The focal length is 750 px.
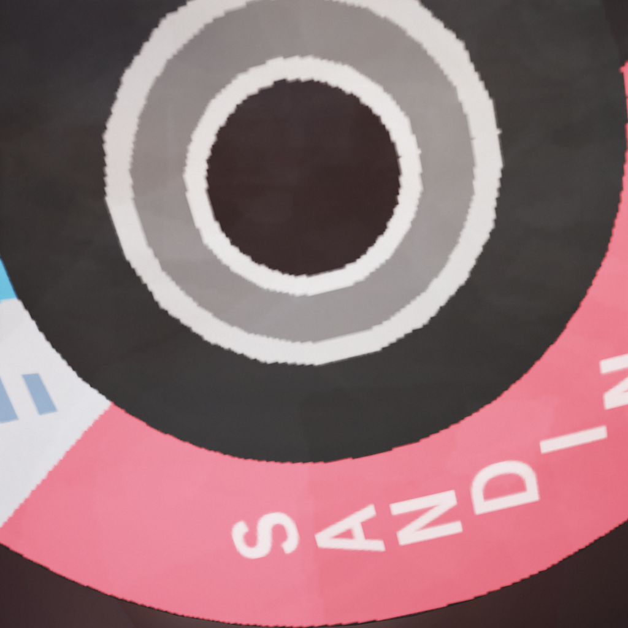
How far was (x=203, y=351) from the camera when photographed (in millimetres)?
61

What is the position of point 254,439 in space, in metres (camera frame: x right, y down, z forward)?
(-0.005, 0.011, 0.064)

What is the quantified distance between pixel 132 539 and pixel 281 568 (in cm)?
1.5

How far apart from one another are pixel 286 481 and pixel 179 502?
0.01m

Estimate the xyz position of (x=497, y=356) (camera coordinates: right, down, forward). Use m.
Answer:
(0.015, 0.003, 0.062)

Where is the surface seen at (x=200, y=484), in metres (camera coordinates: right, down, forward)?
(-0.010, 0.016, 0.069)

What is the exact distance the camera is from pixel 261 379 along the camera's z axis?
6.2 centimetres

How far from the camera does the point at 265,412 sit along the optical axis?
6.3 cm

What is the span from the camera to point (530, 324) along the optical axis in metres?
0.06

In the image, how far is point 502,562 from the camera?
0.241 ft

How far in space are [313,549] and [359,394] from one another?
19 mm

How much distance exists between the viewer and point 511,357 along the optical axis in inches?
2.45

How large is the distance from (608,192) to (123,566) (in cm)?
5.5

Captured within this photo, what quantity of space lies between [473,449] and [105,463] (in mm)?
34

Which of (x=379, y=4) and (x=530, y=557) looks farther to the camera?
(x=530, y=557)

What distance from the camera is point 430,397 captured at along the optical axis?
0.06 metres

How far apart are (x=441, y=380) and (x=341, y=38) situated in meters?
0.03

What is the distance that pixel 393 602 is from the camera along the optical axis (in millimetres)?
75

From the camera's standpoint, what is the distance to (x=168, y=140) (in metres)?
0.06
